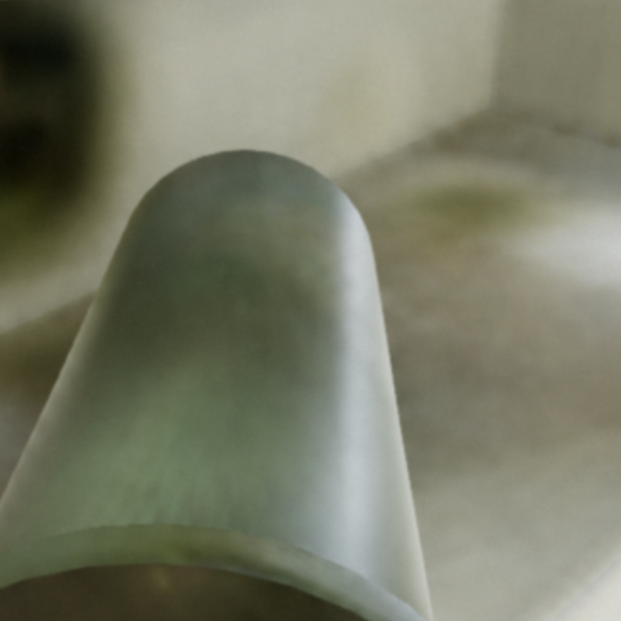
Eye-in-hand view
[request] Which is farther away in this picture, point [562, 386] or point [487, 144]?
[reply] point [487, 144]
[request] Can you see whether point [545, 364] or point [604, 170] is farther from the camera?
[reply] point [604, 170]
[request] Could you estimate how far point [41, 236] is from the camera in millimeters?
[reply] 236 mm
